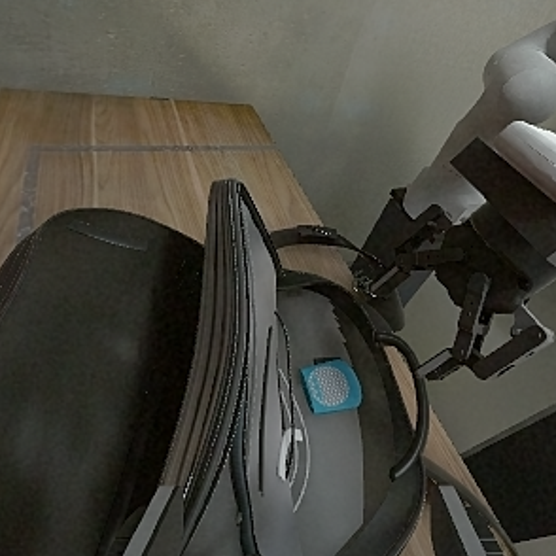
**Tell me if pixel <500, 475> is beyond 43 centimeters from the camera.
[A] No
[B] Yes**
[B] Yes

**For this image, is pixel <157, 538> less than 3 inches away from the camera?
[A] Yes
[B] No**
[B] No

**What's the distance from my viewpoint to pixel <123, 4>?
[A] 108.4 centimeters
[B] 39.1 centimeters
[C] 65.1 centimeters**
[C] 65.1 centimeters

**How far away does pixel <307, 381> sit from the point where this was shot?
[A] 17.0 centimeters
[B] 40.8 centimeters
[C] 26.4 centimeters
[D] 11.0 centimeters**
[B] 40.8 centimeters

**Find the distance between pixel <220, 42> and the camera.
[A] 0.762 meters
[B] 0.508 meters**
[A] 0.762 meters

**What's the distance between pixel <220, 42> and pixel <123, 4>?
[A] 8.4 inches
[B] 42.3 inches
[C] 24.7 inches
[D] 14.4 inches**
[A] 8.4 inches

